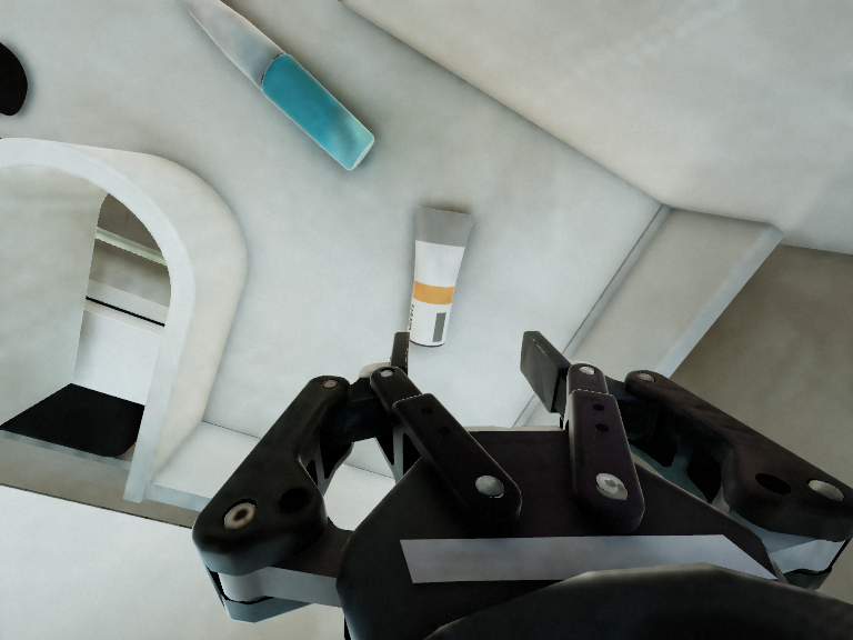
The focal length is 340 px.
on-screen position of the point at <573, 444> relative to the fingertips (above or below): below
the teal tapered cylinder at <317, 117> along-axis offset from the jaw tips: 7.5 cm
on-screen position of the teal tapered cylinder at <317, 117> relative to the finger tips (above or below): above
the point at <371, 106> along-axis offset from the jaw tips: 10.3 cm
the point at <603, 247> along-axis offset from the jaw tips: 10.5 cm
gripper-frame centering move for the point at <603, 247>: right: 12.6 cm, up: 3.0 cm
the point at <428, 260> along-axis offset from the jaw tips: 7.9 cm
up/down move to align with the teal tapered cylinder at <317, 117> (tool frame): up: 11.1 cm
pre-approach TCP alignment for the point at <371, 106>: left: 4.8 cm, up: 12.2 cm
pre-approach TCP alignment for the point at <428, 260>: left: 1.3 cm, up: 2.7 cm
